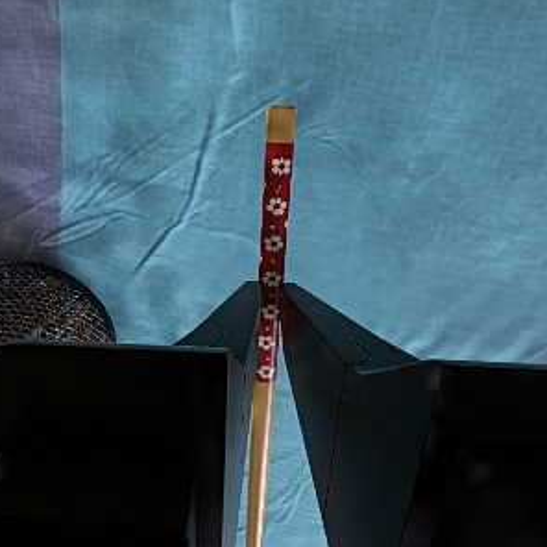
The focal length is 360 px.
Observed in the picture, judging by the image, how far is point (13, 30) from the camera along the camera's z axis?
0.377 ft

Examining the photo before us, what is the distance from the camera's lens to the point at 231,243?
16.1 centimetres

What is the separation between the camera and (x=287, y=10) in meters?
0.12

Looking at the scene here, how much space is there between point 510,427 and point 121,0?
159 millimetres

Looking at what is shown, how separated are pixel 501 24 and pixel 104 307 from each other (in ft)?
0.66

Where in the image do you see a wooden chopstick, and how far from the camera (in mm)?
[267,368], 119 mm

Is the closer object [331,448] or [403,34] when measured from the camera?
[331,448]

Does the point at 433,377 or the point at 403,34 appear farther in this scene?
the point at 403,34

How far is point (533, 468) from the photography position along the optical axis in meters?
0.04

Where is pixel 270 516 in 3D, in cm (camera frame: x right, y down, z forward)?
(-0.7, 14.9, 25.2)

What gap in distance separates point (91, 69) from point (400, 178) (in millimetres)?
133

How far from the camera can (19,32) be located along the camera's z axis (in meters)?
0.12

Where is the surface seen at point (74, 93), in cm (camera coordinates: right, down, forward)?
(-8.3, -7.6, 12.8)

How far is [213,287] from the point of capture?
0.17 m

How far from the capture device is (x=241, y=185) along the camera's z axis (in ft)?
0.49

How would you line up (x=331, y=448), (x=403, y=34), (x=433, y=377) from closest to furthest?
1. (x=433, y=377)
2. (x=331, y=448)
3. (x=403, y=34)

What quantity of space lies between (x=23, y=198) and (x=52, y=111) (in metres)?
0.04

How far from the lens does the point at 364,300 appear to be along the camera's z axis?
0.18 metres
